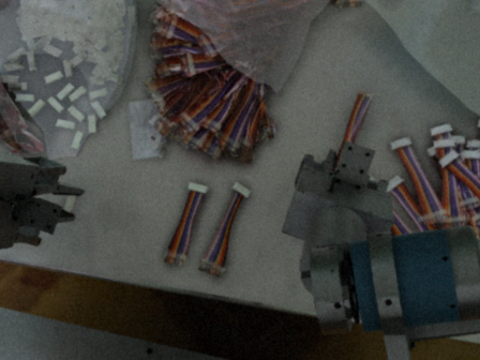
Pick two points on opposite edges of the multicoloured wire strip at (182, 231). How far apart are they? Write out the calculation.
Actual size ≈ 8.4 cm
Edge pixels: (174, 263), (193, 190)
Size in pixels = √((193 − 174)² + (263 − 190)²) = 75 px
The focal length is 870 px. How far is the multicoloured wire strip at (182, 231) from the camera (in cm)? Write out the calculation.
Depth = focal length × actual size ÷ size in pixels = 870 × 8.4 ÷ 75 = 97.4 cm
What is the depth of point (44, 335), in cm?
140.9
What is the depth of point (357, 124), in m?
0.925
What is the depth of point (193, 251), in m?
0.963
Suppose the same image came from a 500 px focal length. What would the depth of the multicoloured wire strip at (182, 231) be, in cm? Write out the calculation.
Depth = focal length × actual size ÷ size in pixels = 500 × 8.4 ÷ 75 = 56.0 cm
